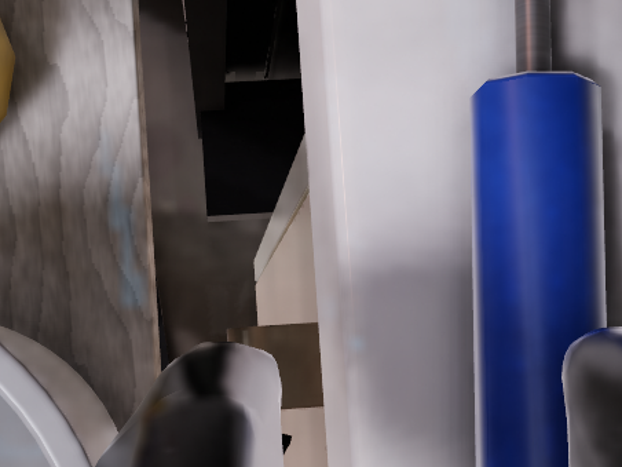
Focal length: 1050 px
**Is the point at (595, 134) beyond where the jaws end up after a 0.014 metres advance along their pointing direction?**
yep

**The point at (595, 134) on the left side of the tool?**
nope

